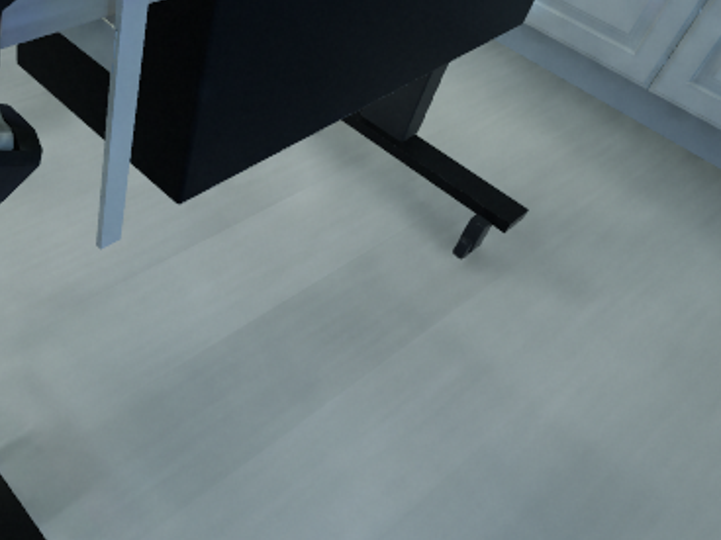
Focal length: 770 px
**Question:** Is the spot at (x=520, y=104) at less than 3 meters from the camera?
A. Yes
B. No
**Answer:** A

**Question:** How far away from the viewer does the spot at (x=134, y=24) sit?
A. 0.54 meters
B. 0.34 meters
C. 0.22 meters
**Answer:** B

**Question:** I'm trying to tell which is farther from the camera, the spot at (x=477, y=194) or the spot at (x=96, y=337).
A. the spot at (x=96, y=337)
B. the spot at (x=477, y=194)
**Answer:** B

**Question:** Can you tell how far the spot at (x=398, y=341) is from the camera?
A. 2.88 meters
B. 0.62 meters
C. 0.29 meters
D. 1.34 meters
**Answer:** D

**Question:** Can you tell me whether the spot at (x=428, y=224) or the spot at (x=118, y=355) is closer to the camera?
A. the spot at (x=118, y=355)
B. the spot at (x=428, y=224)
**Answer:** A

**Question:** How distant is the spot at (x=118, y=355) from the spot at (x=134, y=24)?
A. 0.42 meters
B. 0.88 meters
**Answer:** B

